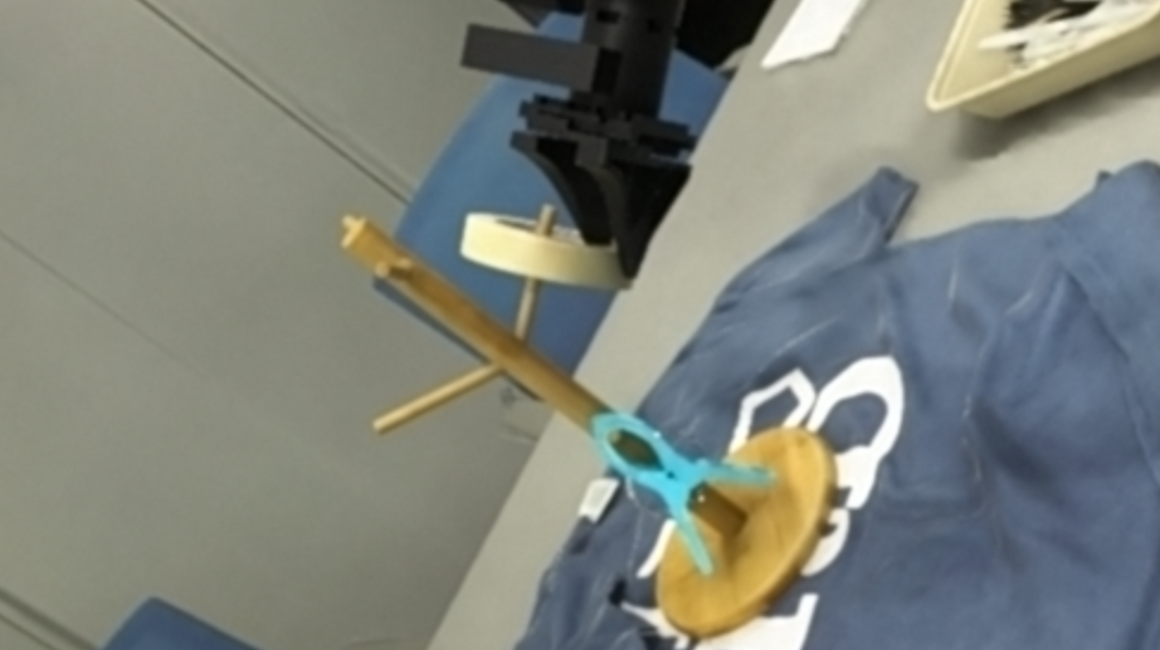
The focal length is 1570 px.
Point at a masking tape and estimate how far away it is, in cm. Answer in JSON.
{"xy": [487, 239], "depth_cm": 97.7}
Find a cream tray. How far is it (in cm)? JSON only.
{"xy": [965, 77], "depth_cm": 119.0}
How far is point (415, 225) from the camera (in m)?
1.857
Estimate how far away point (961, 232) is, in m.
1.108
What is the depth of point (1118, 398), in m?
0.865
